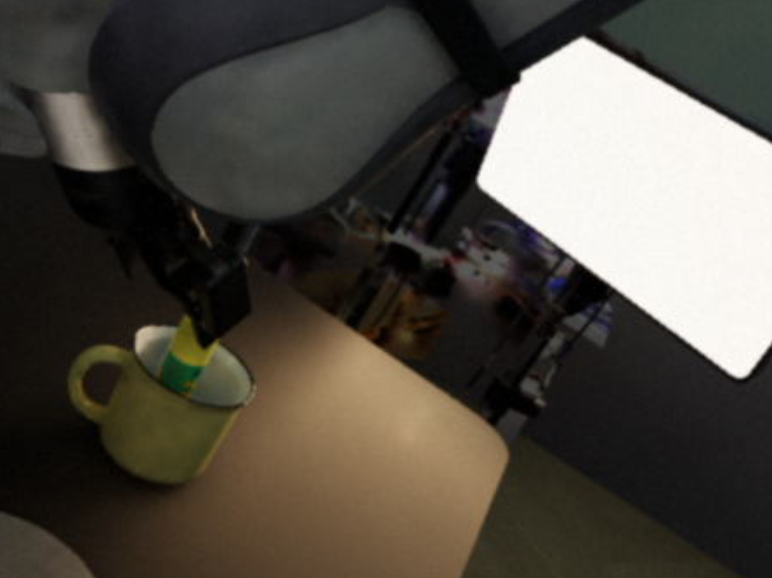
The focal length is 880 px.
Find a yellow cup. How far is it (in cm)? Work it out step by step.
Position in the image: (174, 440)
Opposite edges: (88, 348), (222, 439)
Apparent size = √((222 - 88)² + (439 - 348)²) = 162 px
True size ≈ 11.5 cm
Distance from the camera = focal length · true size / apparent size = 880 · 11.5 / 162 = 62.5 cm
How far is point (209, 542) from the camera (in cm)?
62.2
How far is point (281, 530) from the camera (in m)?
0.672
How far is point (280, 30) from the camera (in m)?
0.230
